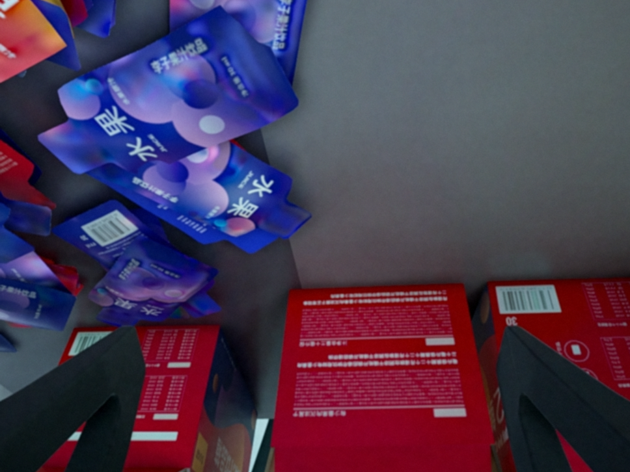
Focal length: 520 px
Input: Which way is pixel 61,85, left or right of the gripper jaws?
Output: left
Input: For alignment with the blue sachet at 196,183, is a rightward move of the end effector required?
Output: no
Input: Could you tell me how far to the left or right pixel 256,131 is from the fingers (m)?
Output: 0.044 meters to the left
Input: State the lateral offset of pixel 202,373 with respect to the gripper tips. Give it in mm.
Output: 113 millimeters to the left
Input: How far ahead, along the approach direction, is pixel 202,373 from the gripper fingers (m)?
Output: about 0.241 meters
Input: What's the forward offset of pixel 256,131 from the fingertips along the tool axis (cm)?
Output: about 21.6 centimeters
